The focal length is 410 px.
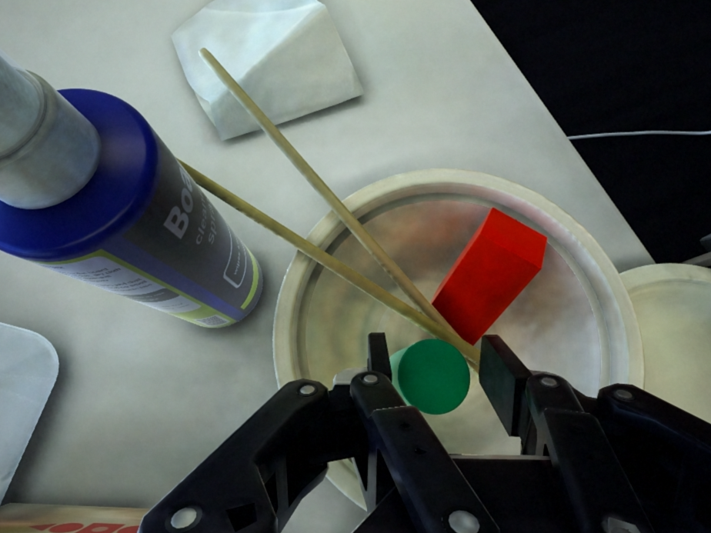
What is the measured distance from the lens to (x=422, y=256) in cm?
23.7

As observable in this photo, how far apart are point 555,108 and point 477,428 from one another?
3.942 ft

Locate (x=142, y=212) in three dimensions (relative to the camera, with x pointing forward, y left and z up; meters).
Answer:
(0.106, 0.056, 0.014)

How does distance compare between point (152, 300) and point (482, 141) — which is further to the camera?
point (482, 141)

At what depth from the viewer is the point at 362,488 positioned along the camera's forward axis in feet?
0.37

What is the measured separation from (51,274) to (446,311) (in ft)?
0.75

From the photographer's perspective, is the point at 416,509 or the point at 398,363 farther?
the point at 398,363

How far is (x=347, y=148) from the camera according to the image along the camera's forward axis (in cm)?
26.3

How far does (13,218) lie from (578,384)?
8.43 inches

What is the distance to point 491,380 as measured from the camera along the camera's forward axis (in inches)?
6.03

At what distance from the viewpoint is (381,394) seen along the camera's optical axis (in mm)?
113

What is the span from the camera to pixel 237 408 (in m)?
0.22

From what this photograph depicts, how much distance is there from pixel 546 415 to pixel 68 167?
0.13 metres

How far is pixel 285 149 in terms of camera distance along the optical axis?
171 mm

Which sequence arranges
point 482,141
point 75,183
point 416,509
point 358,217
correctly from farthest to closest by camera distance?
point 482,141 → point 358,217 → point 75,183 → point 416,509

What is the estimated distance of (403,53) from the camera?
0.934 feet

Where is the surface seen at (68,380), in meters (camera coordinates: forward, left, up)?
(0.222, 0.157, -0.062)
